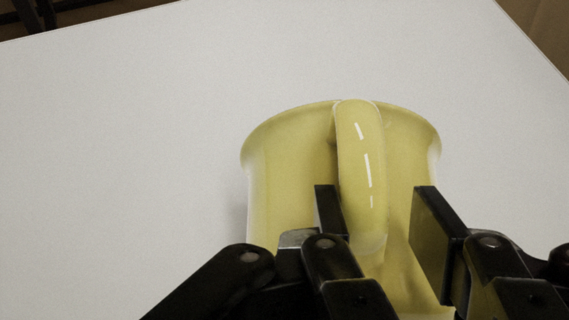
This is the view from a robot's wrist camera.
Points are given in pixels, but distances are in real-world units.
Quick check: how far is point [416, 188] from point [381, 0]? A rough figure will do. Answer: 0.26 m
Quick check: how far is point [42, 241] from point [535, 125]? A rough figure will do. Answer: 0.30 m
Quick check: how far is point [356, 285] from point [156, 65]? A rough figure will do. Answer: 0.28 m
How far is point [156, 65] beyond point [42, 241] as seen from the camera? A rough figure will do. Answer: 0.07 m
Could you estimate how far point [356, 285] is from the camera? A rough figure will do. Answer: 0.10 m
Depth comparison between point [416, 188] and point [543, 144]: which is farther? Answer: Point [543, 144]
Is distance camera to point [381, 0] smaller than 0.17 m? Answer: Nope
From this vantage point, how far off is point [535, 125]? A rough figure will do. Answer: 0.33 m
